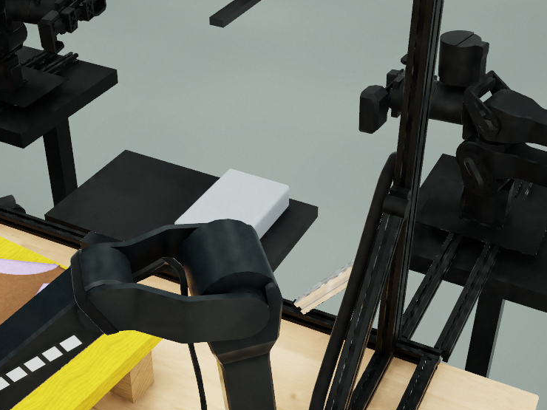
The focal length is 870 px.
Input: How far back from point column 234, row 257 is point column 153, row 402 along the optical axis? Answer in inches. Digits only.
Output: 18.5
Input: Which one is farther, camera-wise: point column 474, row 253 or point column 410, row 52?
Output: point column 474, row 253
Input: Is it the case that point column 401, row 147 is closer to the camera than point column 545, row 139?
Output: Yes
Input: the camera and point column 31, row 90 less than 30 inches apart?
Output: No
